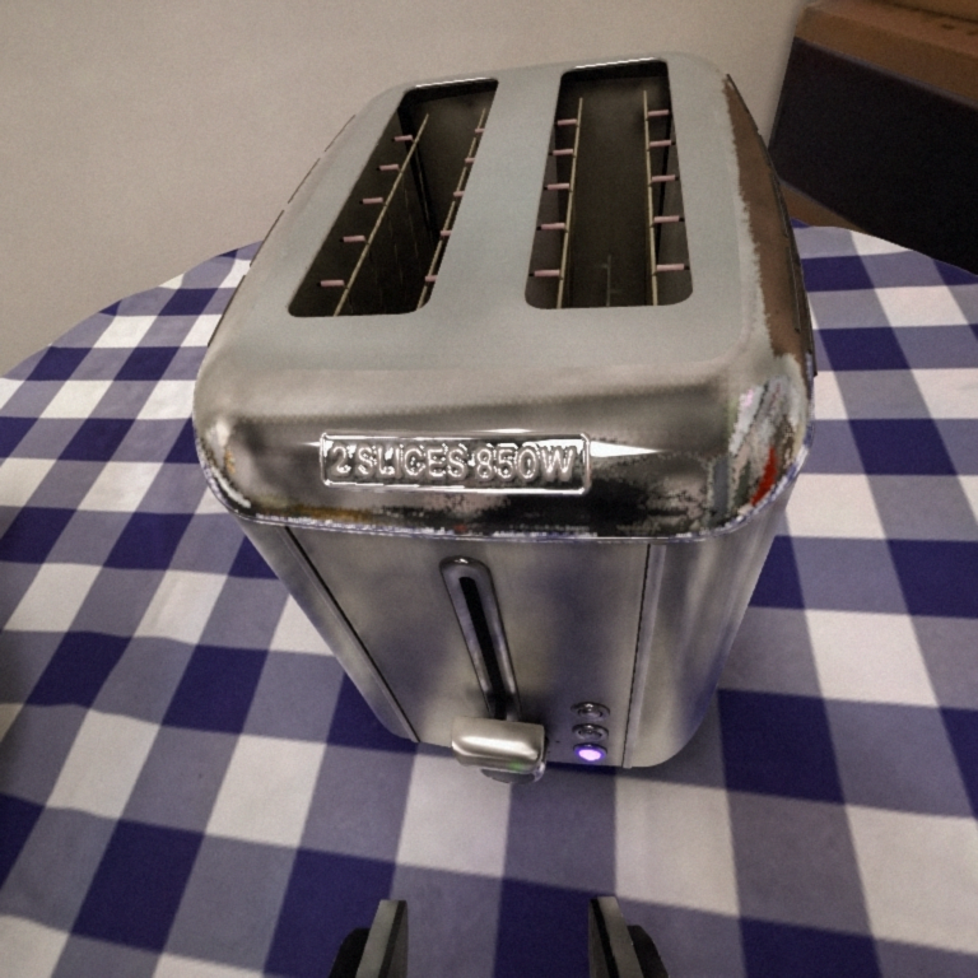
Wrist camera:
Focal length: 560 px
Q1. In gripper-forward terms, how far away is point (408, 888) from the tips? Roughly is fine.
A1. 3 in

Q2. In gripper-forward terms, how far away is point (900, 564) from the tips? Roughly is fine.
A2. 4 in

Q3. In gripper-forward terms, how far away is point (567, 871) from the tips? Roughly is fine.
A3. 3 in

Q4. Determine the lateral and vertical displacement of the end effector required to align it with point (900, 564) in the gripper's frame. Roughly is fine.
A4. 8 in to the right and 4 in up

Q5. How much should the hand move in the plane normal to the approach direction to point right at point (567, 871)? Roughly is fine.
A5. 1 in to the right and 1 in down

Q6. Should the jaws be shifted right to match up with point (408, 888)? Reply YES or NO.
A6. NO

